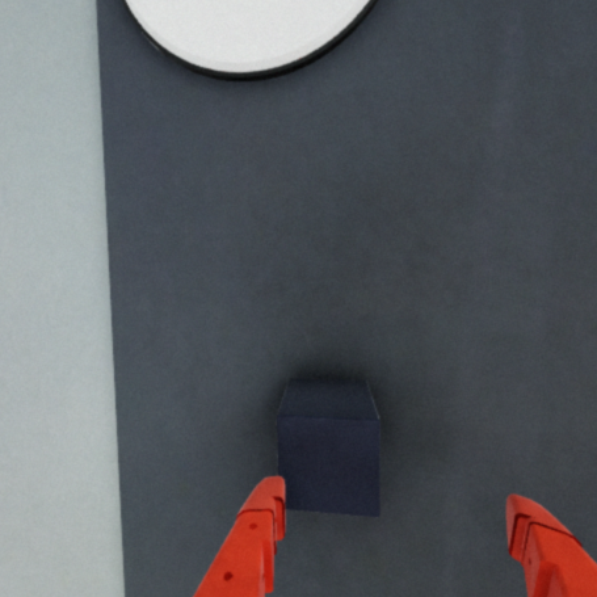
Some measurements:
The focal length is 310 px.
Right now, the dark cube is 0.009 m from the gripper tips.
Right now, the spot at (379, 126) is 0.114 m from the gripper tips.
